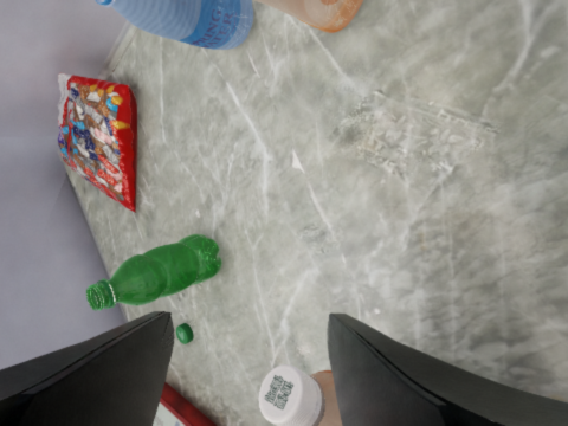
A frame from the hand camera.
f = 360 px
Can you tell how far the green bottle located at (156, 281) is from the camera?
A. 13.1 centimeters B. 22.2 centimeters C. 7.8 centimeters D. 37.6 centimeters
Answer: D. 37.6 centimeters
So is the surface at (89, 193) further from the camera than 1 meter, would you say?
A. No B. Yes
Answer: A. No
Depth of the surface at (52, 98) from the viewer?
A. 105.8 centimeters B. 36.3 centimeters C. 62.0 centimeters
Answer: C. 62.0 centimeters
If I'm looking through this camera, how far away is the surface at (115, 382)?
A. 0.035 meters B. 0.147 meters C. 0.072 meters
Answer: C. 0.072 meters
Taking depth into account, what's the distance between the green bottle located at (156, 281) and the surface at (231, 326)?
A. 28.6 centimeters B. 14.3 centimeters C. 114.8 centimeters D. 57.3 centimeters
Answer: B. 14.3 centimeters
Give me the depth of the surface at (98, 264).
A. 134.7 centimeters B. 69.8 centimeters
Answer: B. 69.8 centimeters
